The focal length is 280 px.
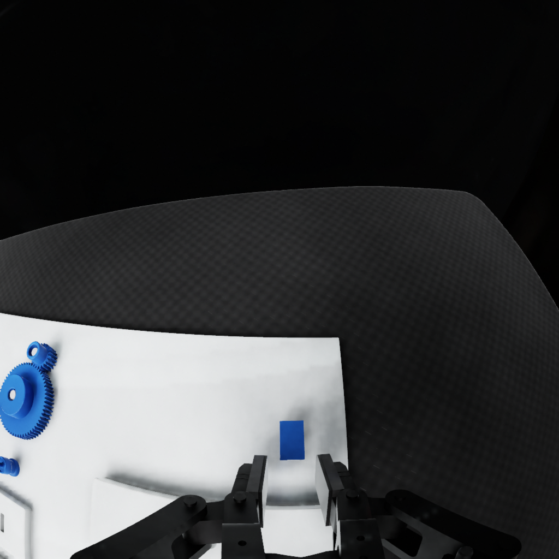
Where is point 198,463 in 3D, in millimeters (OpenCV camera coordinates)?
(-48, 109, 137)

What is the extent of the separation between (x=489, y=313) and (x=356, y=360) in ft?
0.476

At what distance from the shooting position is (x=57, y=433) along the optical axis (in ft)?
0.440

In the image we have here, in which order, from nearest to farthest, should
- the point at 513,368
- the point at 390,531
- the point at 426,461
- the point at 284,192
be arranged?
the point at 390,531
the point at 426,461
the point at 513,368
the point at 284,192

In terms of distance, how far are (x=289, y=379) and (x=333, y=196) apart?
0.205 m

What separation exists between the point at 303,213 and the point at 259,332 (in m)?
0.136

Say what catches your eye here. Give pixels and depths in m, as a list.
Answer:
- blue block (287, 432): 0.129 m

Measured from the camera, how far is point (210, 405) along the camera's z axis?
6.30 inches

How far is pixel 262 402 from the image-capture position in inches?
6.40

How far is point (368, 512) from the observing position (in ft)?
0.236

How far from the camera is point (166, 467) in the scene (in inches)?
5.24

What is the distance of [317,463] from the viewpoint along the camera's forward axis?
120mm

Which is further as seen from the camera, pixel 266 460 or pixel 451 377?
pixel 451 377

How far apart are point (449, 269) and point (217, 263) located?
21.8 cm

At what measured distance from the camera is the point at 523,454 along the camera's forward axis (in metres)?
0.127

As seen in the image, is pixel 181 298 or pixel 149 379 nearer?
pixel 149 379

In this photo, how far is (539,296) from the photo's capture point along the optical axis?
0.217 meters

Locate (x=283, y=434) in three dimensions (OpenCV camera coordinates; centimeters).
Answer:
(0.2, 7.9, 12.8)
